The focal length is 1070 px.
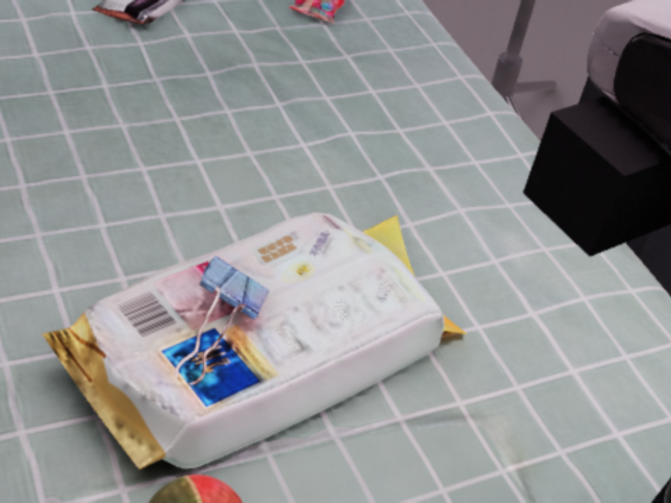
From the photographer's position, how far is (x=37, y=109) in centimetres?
72.8

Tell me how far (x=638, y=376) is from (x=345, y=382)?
0.185m

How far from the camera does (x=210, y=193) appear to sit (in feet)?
2.280

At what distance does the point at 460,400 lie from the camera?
600 millimetres

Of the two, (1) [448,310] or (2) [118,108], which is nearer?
(1) [448,310]

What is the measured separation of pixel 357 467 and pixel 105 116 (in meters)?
0.321

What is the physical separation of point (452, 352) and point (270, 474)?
0.140 meters

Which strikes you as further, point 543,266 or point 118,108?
point 118,108

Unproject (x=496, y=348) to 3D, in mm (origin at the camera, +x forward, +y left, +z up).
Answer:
(631, -96, -58)

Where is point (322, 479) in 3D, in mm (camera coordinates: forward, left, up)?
(546, 7, -117)

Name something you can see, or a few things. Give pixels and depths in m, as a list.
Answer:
- light stand (510, 74): 1.717 m
- blue binder clip (235, 285): 0.543 m

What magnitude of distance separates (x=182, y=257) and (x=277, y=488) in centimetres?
17.2

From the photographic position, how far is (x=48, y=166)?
688mm

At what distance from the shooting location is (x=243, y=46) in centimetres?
81.6

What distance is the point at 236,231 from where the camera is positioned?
674 mm

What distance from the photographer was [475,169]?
0.752m

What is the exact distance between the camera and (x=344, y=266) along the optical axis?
1.945 feet

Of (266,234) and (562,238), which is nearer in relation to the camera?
(266,234)
